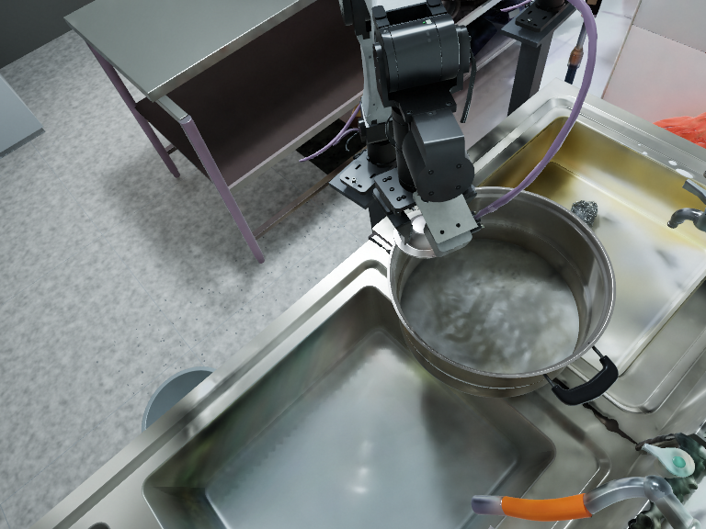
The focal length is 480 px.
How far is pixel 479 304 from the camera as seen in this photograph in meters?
0.807

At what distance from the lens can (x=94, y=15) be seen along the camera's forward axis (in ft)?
5.455

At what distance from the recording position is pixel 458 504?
0.789m

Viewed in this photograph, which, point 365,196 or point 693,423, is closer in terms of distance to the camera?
point 693,423

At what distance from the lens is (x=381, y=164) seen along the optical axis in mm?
955

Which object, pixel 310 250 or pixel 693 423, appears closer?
pixel 693 423

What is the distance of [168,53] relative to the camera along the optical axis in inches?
58.55

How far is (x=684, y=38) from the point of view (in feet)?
4.219

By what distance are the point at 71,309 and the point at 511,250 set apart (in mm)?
1912

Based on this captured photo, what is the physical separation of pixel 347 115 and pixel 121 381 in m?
1.610

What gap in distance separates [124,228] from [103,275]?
10.14 inches

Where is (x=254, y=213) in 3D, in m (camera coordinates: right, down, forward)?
(-0.452, -0.233, 2.185)

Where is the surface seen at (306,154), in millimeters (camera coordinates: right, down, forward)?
(-227, -537, 2336)

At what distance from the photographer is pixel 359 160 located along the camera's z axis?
98.0 centimetres

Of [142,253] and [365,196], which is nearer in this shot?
[365,196]

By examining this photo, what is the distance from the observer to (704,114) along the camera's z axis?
1276 mm

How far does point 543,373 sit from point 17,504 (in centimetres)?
187.2
